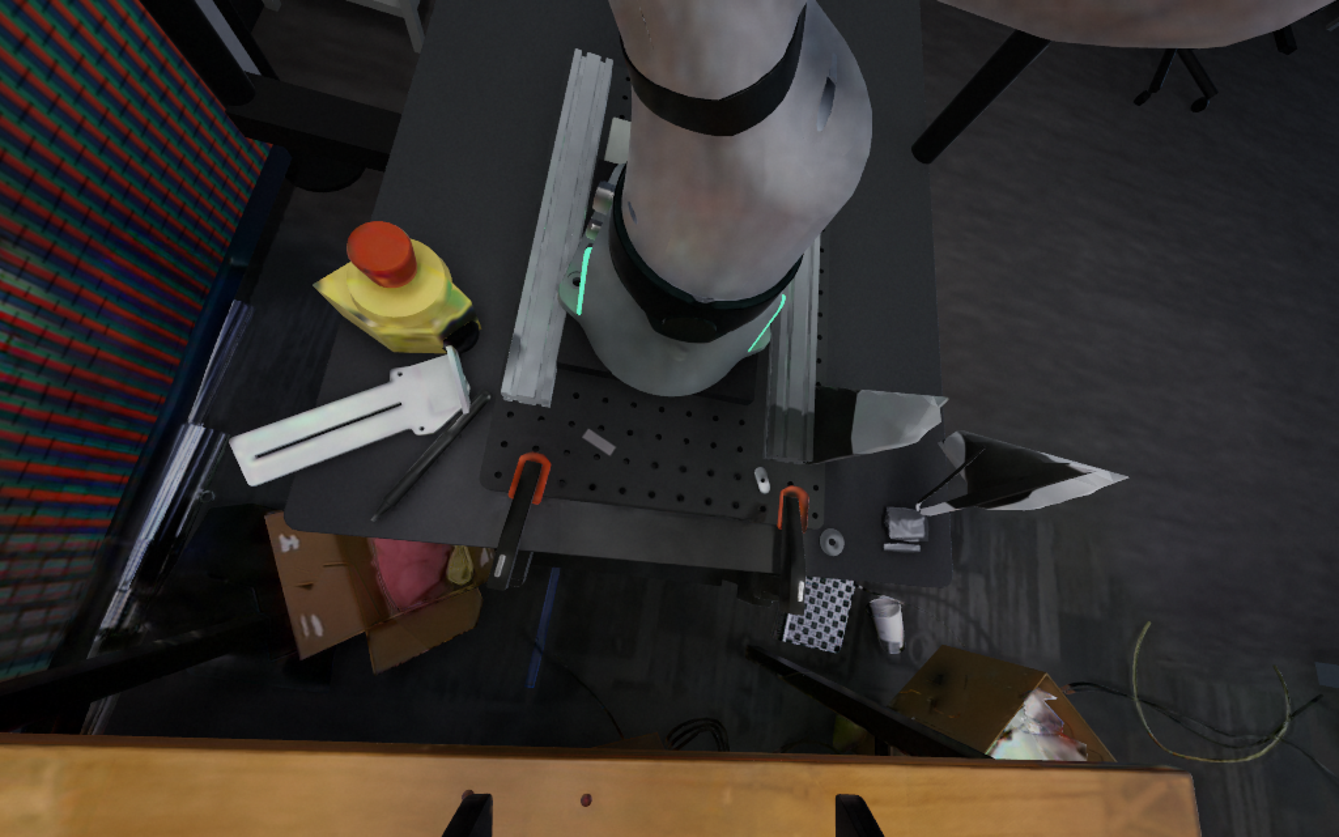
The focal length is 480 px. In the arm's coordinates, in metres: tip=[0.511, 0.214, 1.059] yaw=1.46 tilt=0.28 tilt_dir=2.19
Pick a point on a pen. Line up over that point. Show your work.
Pen: at (440, 447)
Where the gripper would land: (575, 564)
Offset right in the image: about -0.132 m
Offset up in the image: about 0.138 m
Image right, in the arm's axes = (cos(yaw), sin(yaw)) = (cos(1.46), sin(1.46)) = (0.111, 0.994)
Image up, in the arm's axes = (-sin(yaw), cos(yaw)) = (-0.994, 0.111)
Move = offset right * image right + offset up * image up = -0.132 * (0.111, 0.994) + 0.138 * (-0.994, 0.111) = (-0.152, -0.116) m
Goal = tip + move = (0.511, 0.214) + (-0.152, -0.116) = (0.359, 0.098) m
Distance to move = sqrt((-0.152)^2 + (-0.116)^2) = 0.191 m
Lined up before the move (within 0.02 m)? 0.191 >= 0.02, so no
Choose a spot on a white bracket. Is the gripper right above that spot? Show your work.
White bracket: at (440, 379)
Where the gripper would land: (575, 564)
Offset right in the image: about -0.140 m
Offset up in the image: about 0.197 m
Image right, in the arm's axes = (cos(yaw), sin(yaw)) = (cos(1.46), sin(1.46)) = (0.111, 0.994)
Image up, in the arm's axes = (-sin(yaw), cos(yaw)) = (-0.994, 0.111)
Move = offset right * image right + offset up * image up = -0.140 * (0.111, 0.994) + 0.197 * (-0.994, 0.111) = (-0.211, -0.117) m
Goal = tip + move = (0.511, 0.214) + (-0.211, -0.117) = (0.300, 0.097) m
Distance to move = sqrt((-0.211)^2 + (-0.117)^2) = 0.241 m
Lined up (within 0.02 m)? 0.241 >= 0.02, so no
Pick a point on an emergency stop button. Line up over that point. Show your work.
Emergency stop button: at (395, 270)
Where the gripper would land: (575, 564)
Offset right in the image: about -0.153 m
Offset up in the image: about 0.246 m
Image right, in the arm's axes = (cos(yaw), sin(yaw)) = (cos(1.46), sin(1.46)) = (0.111, 0.994)
Image up, in the arm's axes = (-sin(yaw), cos(yaw)) = (-0.994, 0.111)
Move = offset right * image right + offset up * image up = -0.153 * (0.111, 0.994) + 0.246 * (-0.994, 0.111) = (-0.262, -0.125) m
Goal = tip + move = (0.511, 0.214) + (-0.262, -0.125) = (0.249, 0.089) m
Distance to move = sqrt((-0.262)^2 + (-0.125)^2) = 0.290 m
Lined up before the move (within 0.02 m)? 0.290 >= 0.02, so no
